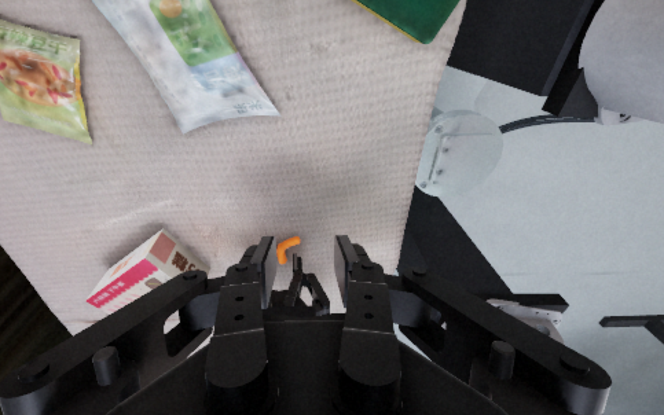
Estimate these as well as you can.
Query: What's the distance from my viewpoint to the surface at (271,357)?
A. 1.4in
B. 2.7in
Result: B
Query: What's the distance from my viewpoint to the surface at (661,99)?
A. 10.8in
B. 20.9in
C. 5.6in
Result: A
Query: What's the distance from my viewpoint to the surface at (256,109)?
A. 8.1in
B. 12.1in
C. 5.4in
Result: B
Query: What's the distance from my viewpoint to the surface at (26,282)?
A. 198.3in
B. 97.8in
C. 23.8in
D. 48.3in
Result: C
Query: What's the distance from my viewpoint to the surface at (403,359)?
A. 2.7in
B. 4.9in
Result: A
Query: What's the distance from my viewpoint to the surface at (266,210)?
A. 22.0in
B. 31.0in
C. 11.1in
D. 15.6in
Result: D
